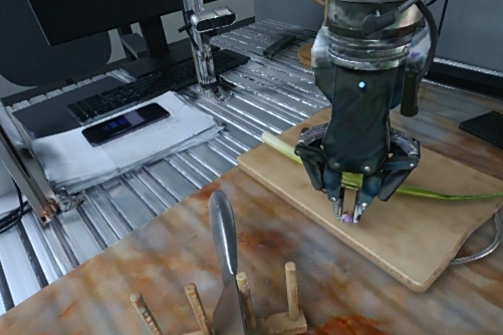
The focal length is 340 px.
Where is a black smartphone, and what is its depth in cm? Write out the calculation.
Pixel: (135, 123)
Endpoints: (86, 139), (164, 108)
Span in the image = sqrt((164 - 86)**2 + (139 - 108)**2) = 84 px
True span ~ 16.4 cm
Depth = focal length * true span / span in the image = 340 * 16.4 / 84 = 66.4 cm
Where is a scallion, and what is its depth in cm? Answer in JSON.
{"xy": [401, 190], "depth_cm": 45.8}
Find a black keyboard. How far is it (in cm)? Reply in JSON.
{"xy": [123, 97], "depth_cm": 77.0}
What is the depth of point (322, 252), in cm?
42.4
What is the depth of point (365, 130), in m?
0.300
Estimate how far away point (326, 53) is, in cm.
27.8
